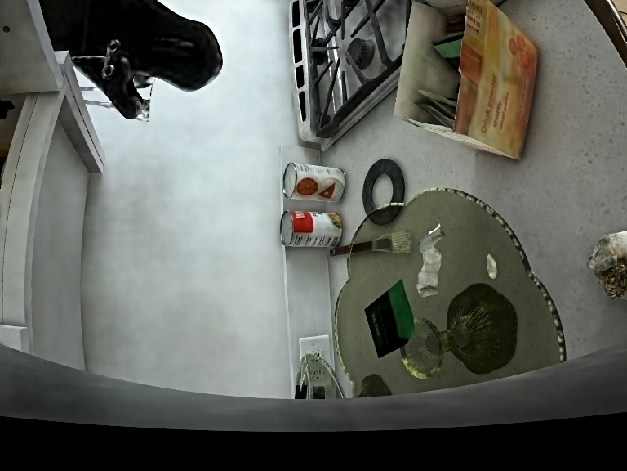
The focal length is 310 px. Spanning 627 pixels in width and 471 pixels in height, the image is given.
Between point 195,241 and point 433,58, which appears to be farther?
point 195,241

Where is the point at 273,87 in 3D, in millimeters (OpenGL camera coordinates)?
(-106, 386, -744)

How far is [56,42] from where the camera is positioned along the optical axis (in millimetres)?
258

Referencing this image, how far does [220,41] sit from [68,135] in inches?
20.42

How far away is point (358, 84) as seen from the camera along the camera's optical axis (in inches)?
25.06

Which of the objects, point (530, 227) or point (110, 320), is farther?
point (110, 320)

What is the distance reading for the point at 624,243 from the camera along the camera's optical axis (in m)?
0.14

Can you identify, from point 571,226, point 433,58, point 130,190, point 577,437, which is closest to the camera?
point 577,437

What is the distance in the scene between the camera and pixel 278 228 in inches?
26.74

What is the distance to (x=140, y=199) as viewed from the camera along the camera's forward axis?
0.56 meters

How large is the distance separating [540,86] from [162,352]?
726 mm

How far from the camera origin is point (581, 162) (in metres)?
0.21

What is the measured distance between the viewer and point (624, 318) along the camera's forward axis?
168 millimetres

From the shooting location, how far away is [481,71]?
21.5 centimetres

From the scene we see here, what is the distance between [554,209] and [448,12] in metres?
0.23

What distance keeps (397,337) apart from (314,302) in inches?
14.53

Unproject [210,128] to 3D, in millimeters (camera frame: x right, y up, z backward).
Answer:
(-236, 244, -653)
